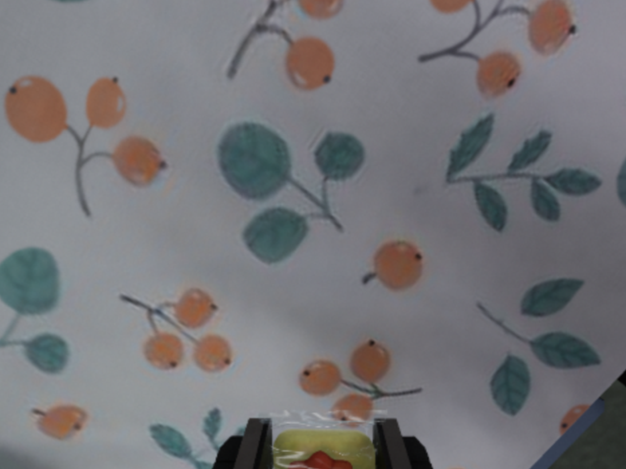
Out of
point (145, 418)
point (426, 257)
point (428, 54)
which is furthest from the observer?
point (145, 418)

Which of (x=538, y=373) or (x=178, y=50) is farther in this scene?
(x=538, y=373)

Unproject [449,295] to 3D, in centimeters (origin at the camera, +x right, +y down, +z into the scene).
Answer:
(6.9, 3.1, 21.4)

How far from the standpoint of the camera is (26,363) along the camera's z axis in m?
0.227

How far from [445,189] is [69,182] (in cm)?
17.8

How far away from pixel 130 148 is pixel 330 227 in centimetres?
10.0

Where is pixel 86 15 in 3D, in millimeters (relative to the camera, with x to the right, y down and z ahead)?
(-97, -94, 188)

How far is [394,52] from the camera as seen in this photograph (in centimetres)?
18.9

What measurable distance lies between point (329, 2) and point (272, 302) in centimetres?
14.0

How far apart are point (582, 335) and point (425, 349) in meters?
0.081

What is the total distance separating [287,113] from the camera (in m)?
0.195

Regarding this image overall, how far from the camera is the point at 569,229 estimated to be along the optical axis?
206 millimetres

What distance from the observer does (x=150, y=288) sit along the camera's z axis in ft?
0.708

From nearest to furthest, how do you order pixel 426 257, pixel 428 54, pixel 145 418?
pixel 428 54 → pixel 426 257 → pixel 145 418

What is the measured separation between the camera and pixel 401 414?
23.1 cm

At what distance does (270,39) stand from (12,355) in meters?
0.206

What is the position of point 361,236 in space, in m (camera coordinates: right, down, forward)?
(0.024, 0.001, 0.208)

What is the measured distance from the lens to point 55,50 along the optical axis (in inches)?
7.52

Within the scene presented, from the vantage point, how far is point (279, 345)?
222mm

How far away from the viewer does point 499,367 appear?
0.223 m

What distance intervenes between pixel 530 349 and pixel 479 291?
4.4 centimetres

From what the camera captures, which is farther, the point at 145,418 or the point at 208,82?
the point at 145,418

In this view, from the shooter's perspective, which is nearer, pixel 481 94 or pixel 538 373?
pixel 481 94
